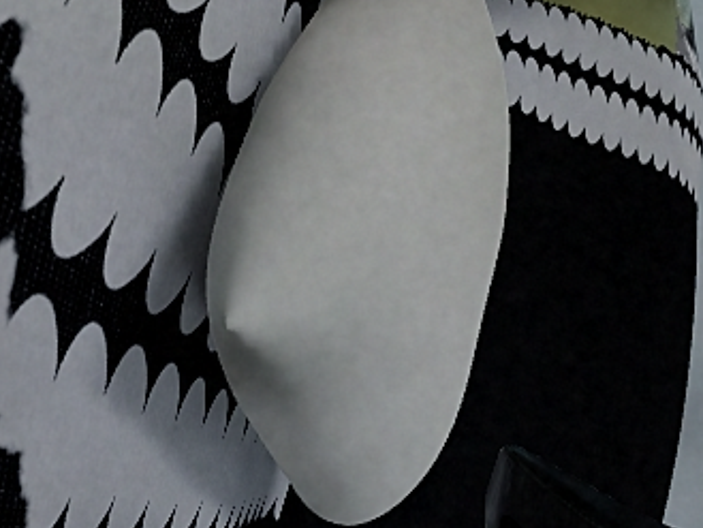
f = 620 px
So how far away from us is the small white cushion near (381, 377) in this picture?
14.5 centimetres

Depth to the spot at pixel (674, 97), please.
50.3 centimetres

Quick one: depth of the spot at pixel (355, 154)?
13.8 centimetres

Judging by depth only, is the spot at pixel (492, 210) nearer to the viewer than the spot at pixel (646, 377)?
yes

Of the spot at pixel (180, 161) and the spot at pixel (71, 204), which sits deeper in the scene?
the spot at pixel (180, 161)

Is the spot at pixel (556, 146) less than 20 centimetres out from the lens?
no

The small white cushion near (381, 377) to the spot at pixel (492, 210), how far?
9.0 centimetres

